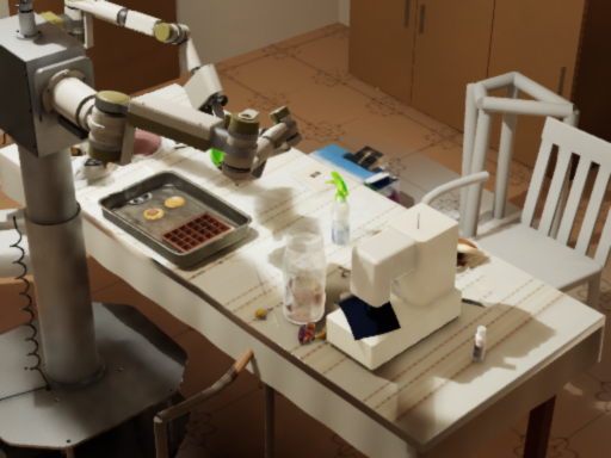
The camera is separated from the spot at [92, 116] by 270 cm.
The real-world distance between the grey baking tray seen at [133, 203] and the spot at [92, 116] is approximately 91 cm.
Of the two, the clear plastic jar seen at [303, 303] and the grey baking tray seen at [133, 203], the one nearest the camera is the clear plastic jar.
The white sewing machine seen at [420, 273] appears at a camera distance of 296 cm.
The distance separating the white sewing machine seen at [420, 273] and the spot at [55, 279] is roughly 103 cm.
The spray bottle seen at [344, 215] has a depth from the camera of 336 cm.
